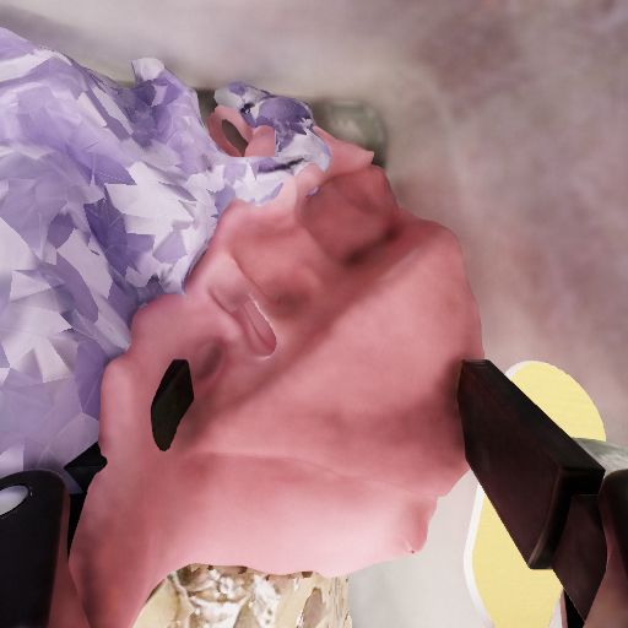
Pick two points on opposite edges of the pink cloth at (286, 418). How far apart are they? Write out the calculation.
Real size: about 14.4 cm
Edges: (258, 570), (339, 140)
Size in the image = sqrt((339 - 258)^2 + (570 - 140)^2) = 438 px
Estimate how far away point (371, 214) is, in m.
0.140
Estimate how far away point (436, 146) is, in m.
0.129
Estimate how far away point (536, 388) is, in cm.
24.8
